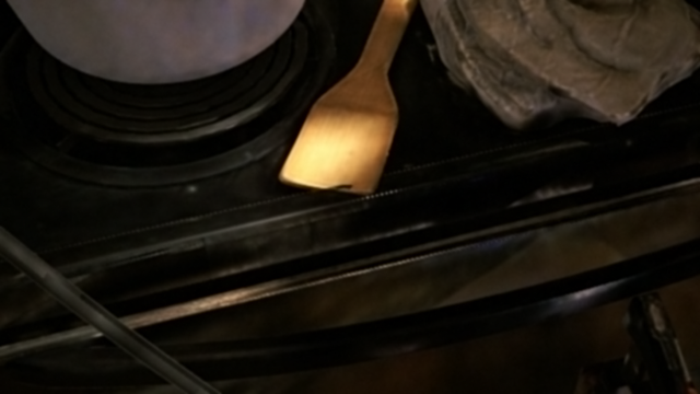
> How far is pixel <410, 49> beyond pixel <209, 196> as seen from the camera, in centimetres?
approximately 9.2 centimetres
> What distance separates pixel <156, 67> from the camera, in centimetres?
approximately 61.6 centimetres
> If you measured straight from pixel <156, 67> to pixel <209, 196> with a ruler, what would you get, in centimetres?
approximately 8.9 centimetres
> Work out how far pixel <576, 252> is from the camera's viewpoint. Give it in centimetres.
approximately 66.9 centimetres
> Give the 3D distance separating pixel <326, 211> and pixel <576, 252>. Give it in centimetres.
approximately 19.3 centimetres
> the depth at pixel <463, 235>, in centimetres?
approximately 63.8 centimetres
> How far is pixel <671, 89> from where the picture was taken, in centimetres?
approximately 66.4 centimetres
